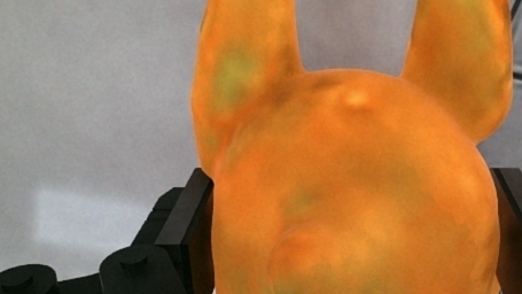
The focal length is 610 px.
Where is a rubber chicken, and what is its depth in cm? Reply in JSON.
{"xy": [345, 264], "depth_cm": 10.1}
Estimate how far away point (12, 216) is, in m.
0.260
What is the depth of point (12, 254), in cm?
27.0
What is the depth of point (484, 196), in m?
0.124
